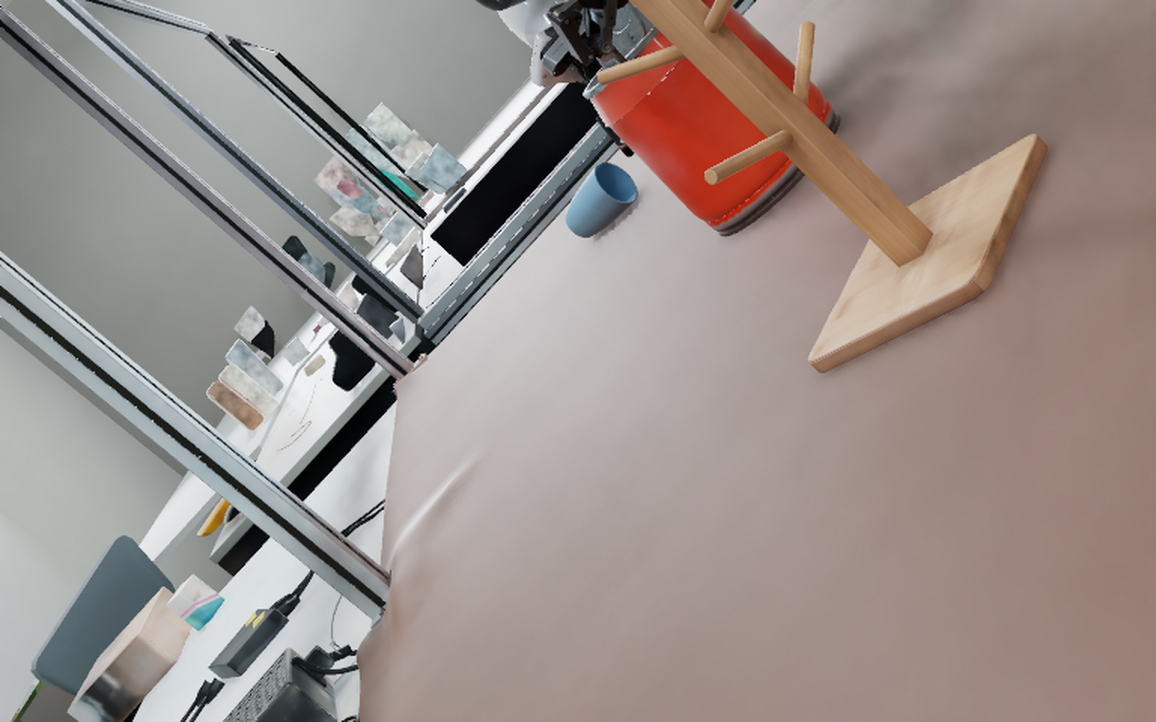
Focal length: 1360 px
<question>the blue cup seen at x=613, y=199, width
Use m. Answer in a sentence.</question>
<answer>The breadth of the blue cup seen at x=613, y=199 is about 0.07 m.</answer>
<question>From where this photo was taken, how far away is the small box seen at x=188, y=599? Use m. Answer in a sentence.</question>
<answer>Relative to the camera, the small box seen at x=188, y=599 sits at a depth of 2.52 m.</answer>
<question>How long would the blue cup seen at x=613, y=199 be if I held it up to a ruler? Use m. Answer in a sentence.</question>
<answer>The maximum extent of the blue cup seen at x=613, y=199 is roughly 0.12 m.</answer>
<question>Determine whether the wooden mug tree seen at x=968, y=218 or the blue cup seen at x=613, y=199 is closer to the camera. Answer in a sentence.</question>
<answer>Comparing how far the wooden mug tree seen at x=968, y=218 and the blue cup seen at x=613, y=199 are from the camera, the nearer is the wooden mug tree.</answer>
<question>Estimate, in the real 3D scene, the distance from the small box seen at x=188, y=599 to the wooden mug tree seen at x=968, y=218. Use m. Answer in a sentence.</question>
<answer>The 3D distance between the small box seen at x=188, y=599 and the wooden mug tree seen at x=968, y=218 comes to 1.96 m.</answer>
